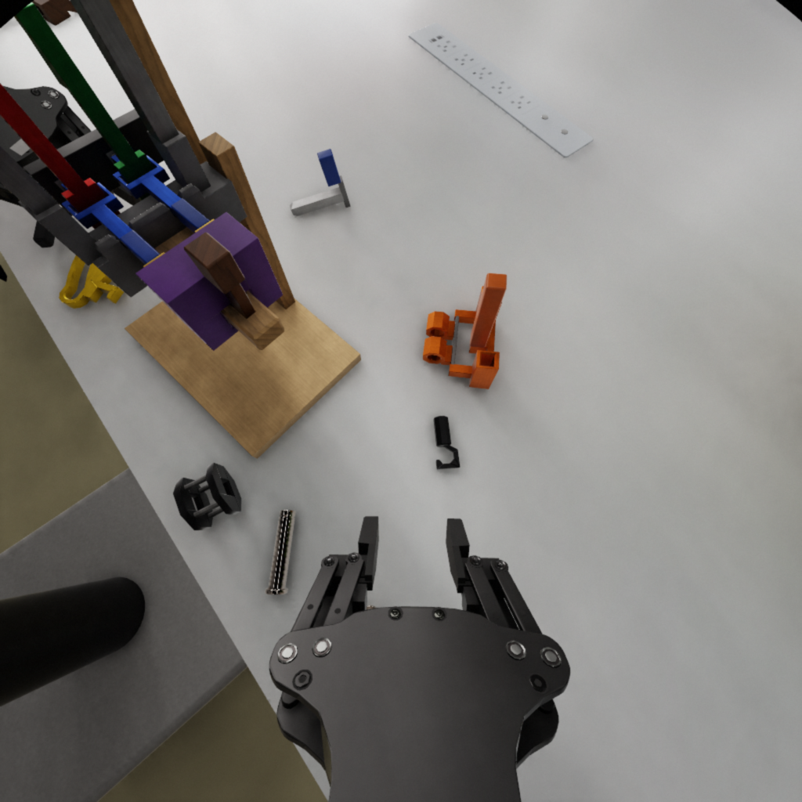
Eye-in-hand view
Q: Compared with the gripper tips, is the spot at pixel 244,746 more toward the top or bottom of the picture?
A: Bottom.
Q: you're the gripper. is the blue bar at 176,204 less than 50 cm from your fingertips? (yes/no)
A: Yes.
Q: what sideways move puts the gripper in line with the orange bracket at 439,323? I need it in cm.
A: Right: 2.8 cm.
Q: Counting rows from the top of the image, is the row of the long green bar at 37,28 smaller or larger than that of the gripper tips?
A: Smaller.
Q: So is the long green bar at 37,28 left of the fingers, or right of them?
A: Left.
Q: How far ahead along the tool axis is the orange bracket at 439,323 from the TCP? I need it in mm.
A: 177 mm.
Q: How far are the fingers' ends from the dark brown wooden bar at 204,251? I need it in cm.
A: 15.8 cm.
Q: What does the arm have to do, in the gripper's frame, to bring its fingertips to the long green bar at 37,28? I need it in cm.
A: Left: 14.6 cm, then up: 21.3 cm, then forward: 2.6 cm.
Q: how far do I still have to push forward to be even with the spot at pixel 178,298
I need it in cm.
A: 1.7 cm.
